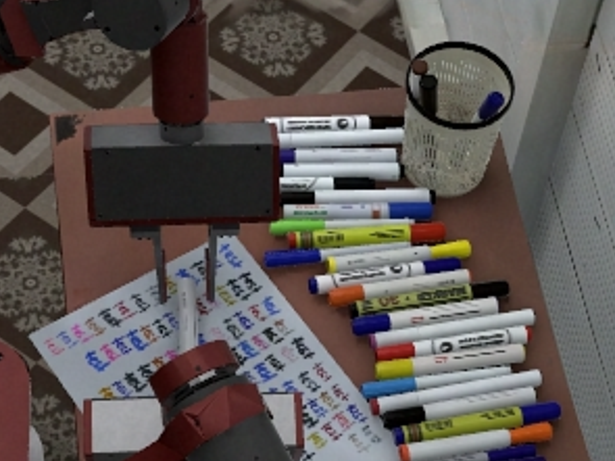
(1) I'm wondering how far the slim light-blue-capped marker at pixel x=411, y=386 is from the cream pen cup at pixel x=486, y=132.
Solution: 0.24m
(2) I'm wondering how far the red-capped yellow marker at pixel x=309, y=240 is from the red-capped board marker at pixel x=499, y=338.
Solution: 0.20m
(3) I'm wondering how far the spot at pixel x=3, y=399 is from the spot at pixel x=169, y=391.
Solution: 0.87m
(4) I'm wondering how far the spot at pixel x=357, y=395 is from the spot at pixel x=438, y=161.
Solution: 0.24m
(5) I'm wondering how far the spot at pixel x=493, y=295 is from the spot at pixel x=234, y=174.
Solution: 0.27m
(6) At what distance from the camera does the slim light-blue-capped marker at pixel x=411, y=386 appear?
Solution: 1.37m
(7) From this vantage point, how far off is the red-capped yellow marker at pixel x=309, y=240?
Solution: 1.45m
